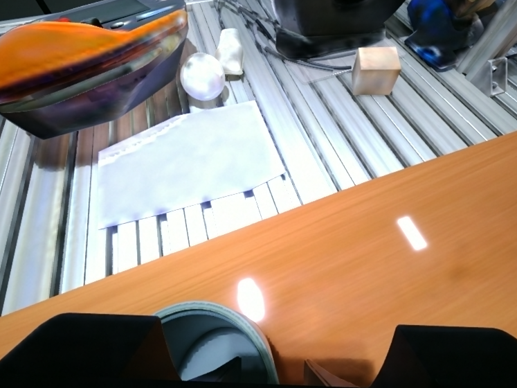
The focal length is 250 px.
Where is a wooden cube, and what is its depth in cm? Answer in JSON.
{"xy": [379, 67], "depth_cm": 30.7}
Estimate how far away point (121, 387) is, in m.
0.031
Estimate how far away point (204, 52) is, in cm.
41.5
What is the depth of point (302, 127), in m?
0.326
